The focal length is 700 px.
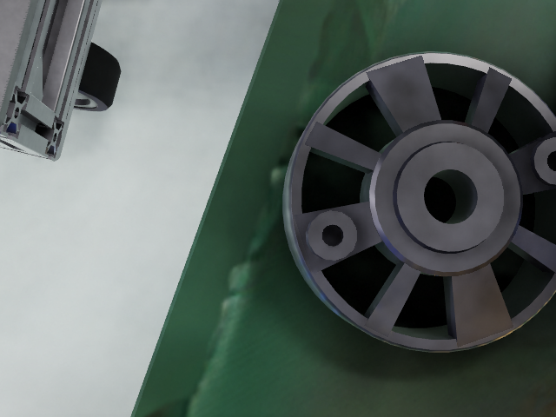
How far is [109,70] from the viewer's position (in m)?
0.656

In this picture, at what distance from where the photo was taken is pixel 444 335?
0.175m

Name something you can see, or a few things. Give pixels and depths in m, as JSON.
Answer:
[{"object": "dark grey end cap", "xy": [319, 233], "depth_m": 0.162}]

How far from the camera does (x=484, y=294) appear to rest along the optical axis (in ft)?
0.546

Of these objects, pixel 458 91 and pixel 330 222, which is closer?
pixel 330 222

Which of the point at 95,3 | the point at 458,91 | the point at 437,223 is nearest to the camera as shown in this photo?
the point at 437,223

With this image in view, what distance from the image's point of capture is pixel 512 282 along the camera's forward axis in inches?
7.48

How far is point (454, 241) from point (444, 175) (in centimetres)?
1.9

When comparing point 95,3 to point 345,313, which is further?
point 95,3

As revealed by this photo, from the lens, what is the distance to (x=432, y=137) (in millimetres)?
164

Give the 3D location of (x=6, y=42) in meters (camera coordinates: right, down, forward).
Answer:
(-0.142, -0.087, 0.372)

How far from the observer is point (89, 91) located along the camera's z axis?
0.638 metres

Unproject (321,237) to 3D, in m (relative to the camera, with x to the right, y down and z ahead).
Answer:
(0.010, 0.007, 0.162)

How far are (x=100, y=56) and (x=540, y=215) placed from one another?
1.720 feet

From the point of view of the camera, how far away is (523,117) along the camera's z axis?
18.2cm

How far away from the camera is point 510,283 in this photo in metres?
0.191

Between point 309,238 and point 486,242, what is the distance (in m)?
0.042

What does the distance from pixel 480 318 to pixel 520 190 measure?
0.032m
